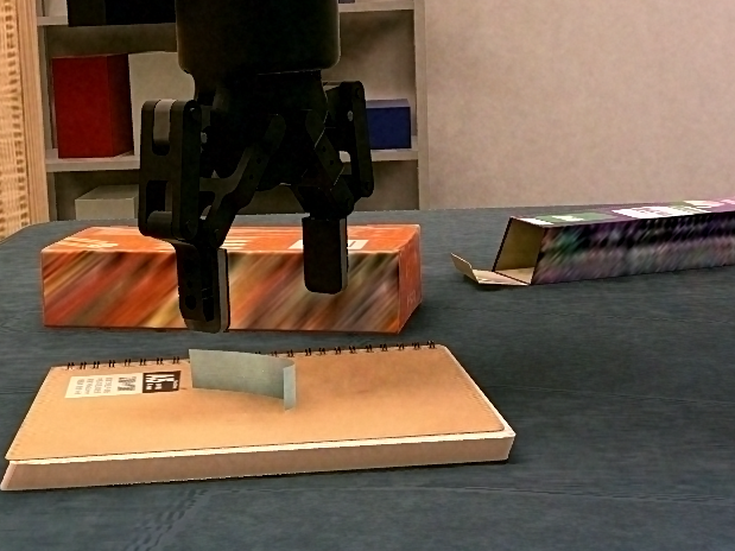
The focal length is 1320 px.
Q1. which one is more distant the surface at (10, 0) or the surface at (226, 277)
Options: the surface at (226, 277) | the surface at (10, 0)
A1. the surface at (10, 0)

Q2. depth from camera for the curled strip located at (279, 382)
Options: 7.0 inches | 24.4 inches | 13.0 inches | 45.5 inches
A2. 24.4 inches

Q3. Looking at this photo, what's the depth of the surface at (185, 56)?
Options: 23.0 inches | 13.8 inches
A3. 23.0 inches

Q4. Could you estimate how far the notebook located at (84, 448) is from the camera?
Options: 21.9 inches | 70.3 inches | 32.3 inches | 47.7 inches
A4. 21.9 inches

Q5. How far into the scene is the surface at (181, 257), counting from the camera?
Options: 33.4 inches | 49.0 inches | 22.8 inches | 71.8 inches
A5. 22.8 inches

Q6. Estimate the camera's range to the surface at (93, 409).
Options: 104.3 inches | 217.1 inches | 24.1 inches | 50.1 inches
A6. 24.1 inches

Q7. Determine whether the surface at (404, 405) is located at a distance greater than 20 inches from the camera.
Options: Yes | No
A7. Yes

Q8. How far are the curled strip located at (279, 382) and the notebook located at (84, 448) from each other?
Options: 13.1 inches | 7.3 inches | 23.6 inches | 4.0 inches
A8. 4.0 inches

